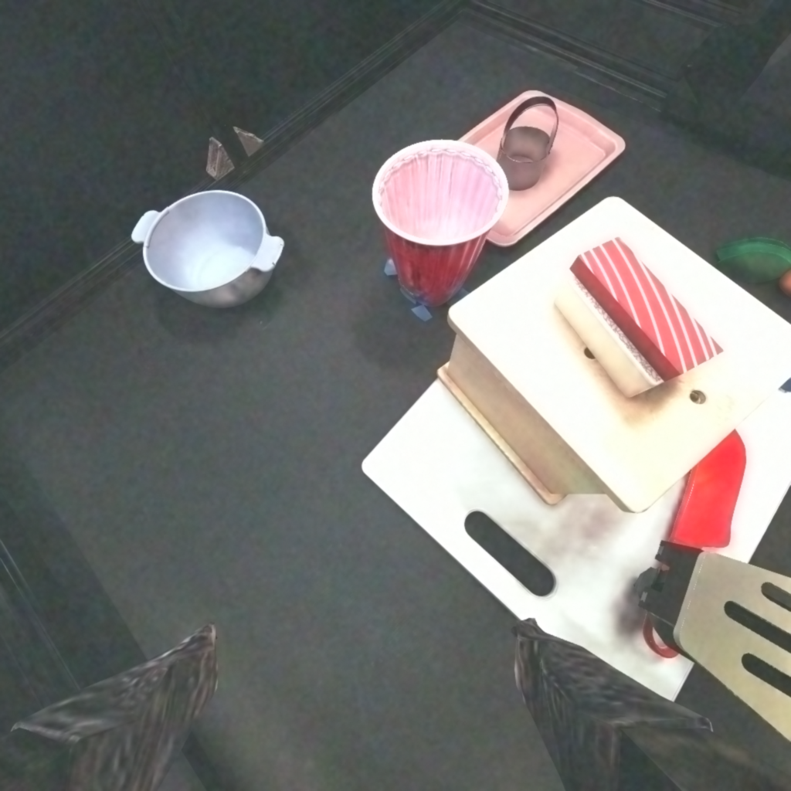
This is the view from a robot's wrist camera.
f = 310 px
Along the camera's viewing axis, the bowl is 13.8 in out.
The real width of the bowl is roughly 4.7 in.
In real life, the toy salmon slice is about 2.9 in long.
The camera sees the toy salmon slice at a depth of 6.1 in.
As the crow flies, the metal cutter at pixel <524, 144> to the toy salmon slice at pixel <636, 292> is 12.7 in.
